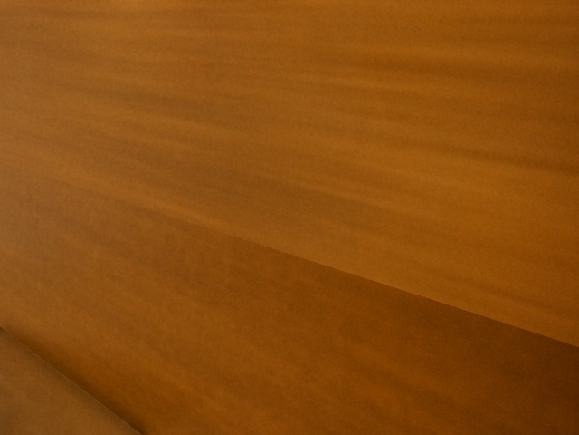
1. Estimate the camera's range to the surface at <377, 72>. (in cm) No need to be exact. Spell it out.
seventeen centimetres
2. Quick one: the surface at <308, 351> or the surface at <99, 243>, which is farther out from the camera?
the surface at <99, 243>
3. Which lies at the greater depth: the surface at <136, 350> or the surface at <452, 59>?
the surface at <136, 350>
